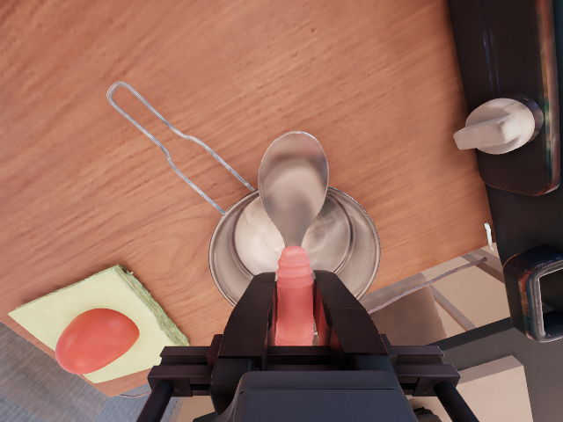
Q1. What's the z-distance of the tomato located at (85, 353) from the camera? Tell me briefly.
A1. 13.3 cm.

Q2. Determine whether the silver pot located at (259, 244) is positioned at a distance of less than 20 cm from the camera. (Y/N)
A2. Y.

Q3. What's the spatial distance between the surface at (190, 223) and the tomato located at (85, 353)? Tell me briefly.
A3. I get 12.0 cm.

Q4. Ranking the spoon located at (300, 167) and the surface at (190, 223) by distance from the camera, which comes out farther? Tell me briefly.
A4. The surface at (190, 223), by depth.

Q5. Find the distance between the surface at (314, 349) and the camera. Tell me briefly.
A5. 6.6 cm from the camera.

